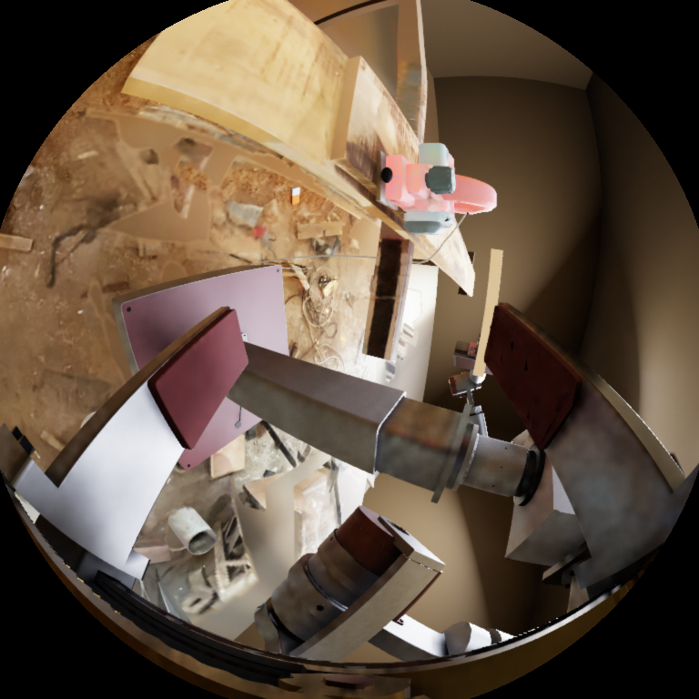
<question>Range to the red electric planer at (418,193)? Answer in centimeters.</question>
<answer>29 cm, roughly.</answer>
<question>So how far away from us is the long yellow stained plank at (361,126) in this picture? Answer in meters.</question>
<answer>Around 0.22 m.</answer>
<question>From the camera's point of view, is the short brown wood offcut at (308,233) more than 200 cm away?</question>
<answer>No</answer>
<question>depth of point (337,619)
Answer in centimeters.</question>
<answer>It's 10 cm away.</answer>
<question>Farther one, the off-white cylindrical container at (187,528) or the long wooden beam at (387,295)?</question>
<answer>Looks like the off-white cylindrical container.</answer>
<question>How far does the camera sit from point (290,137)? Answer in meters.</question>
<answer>Point (290,137) sits about 0.17 m away.</answer>
